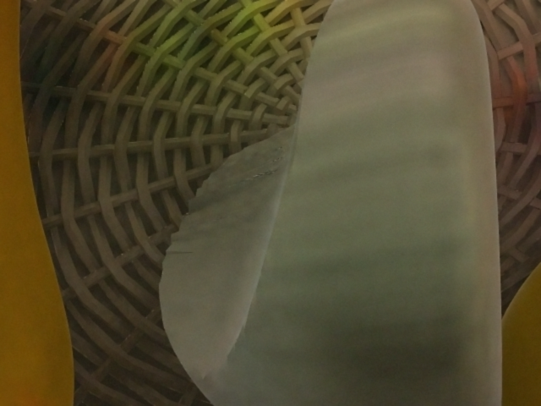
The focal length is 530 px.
Operator: Is pixel (107, 28) nearer to the camera than pixel (235, 227), or the other way round? Format: JSON
Robot: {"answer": "pixel (235, 227)"}
Operator: From where the camera is, is pixel (531, 28) the more distant one compared to pixel (512, 401)? Format: JSON
Robot: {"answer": true}
Operator: Straight-line distance, pixel (235, 227) to pixel (107, 28), in cm? Format: JSON
Robot: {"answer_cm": 7.6}
Operator: Estimate depth: pixel (60, 45). In cm, please. Format: JSON
Robot: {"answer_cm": 13.7}
Operator: Using depth, how far is pixel (512, 401) from pixel (27, 178), in cm? Format: JSON
Robot: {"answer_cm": 10.2}
Operator: the depth at pixel (166, 141), in cm? Format: JSON
Robot: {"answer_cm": 13.4}
